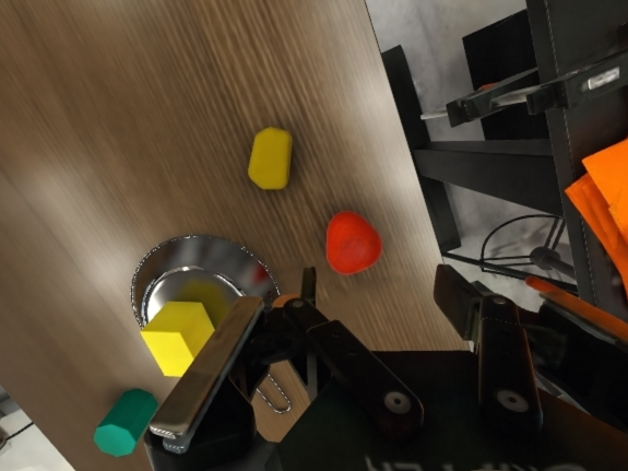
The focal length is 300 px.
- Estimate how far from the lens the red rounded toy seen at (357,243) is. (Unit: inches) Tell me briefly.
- About 8.0 inches from the camera.
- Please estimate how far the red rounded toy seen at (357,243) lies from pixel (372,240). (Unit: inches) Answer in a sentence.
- It's about 0.5 inches.
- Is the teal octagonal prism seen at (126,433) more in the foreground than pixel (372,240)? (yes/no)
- no
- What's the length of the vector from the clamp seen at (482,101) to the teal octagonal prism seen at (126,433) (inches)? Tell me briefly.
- About 16.5 inches.
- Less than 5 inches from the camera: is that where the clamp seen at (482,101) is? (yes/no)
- no
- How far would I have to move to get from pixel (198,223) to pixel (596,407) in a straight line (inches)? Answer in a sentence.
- I'd say 9.6 inches.
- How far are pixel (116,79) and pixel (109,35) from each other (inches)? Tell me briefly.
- About 1.1 inches apart.
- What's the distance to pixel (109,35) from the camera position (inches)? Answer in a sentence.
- It's 8.0 inches away.
